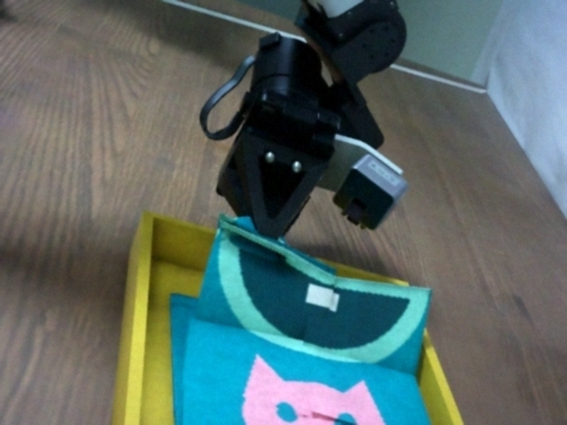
Input: For this image, determine the depth of the spot at [339, 236].
Output: It's about 1.005 metres away.
Input: Which is further into the scene, the spot at [69, 289] or the spot at [551, 135]?
Output: The spot at [551, 135] is the more distant one.
Input: Relative to the spot at [315, 27], how far back does the spot at [72, 1] sit?
Output: The gap is 0.544 metres.
Input: distance the spot at [266, 46] and the spot at [72, 1]
Output: Close to 0.642 metres.
Input: What's the depth to the spot at [266, 46]?
Output: Somewhere near 0.860 metres.
Input: camera to the spot at [278, 300] distance pls
Output: Roughly 0.729 metres from the viewpoint.
